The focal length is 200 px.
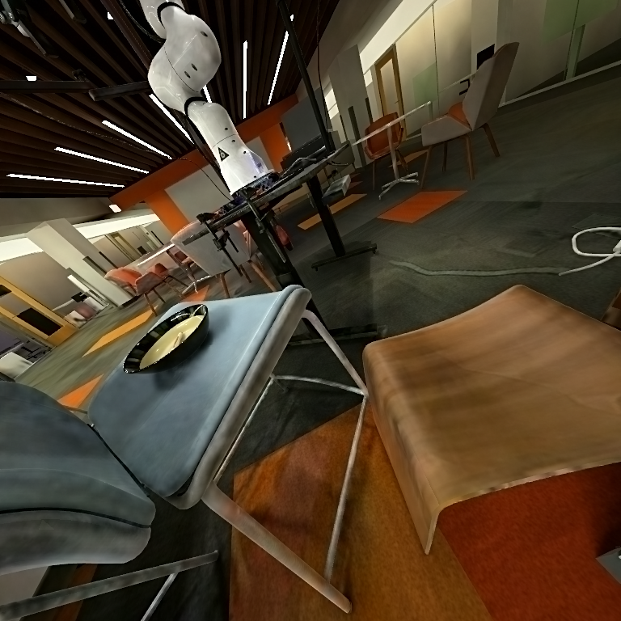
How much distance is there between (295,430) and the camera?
34.04 inches

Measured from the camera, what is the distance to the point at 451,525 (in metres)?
0.508

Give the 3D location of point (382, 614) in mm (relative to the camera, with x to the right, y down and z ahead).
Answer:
(162, 681, 457)

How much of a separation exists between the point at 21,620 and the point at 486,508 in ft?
4.928

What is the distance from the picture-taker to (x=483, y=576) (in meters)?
0.439

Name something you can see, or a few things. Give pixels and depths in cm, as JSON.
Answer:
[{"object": "wooden stool", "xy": [504, 367], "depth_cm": 39.6}, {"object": "blue chair", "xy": [179, 414], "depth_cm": 32.0}]

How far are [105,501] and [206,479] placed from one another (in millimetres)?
86

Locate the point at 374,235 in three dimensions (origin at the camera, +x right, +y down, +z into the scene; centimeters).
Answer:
(63.9, -74.3, 202.3)

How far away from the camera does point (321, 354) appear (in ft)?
3.705

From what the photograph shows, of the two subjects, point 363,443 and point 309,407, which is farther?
point 309,407

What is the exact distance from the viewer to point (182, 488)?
24.7cm

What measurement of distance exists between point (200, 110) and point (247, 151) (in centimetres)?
15.7

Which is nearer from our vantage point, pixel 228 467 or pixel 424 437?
pixel 424 437

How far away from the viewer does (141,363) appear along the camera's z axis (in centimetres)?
45.4

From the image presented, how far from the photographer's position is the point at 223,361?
0.377 m

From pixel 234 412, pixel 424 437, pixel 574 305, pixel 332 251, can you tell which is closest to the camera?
pixel 234 412

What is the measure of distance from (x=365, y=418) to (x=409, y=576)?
14.54 inches

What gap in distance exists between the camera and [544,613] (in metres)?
0.386
